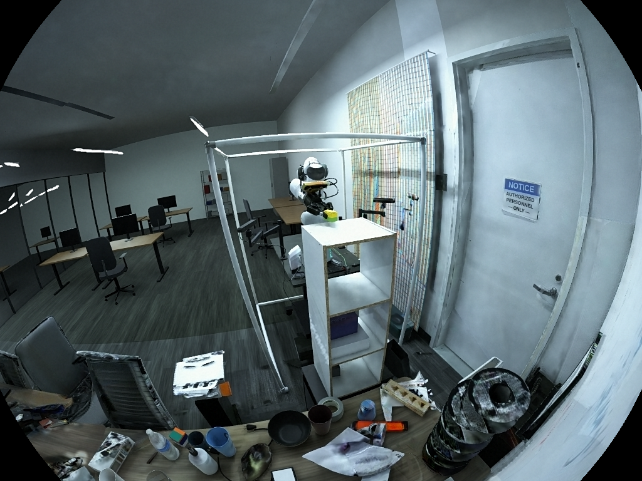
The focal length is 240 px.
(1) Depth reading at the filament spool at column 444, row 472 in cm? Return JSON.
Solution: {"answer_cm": 49.9}
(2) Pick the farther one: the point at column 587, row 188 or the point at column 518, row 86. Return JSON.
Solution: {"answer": "point at column 518, row 86"}
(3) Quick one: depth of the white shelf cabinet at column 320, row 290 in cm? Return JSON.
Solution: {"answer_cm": 96.0}
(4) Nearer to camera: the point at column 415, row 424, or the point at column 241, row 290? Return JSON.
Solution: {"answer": "point at column 415, row 424"}
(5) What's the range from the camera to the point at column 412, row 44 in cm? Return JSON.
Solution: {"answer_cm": 151.5}
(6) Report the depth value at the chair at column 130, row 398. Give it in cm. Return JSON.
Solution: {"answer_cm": 68.2}
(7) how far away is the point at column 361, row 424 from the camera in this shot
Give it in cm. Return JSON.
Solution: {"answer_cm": 77.0}
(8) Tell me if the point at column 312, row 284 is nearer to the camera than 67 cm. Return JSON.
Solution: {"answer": false}
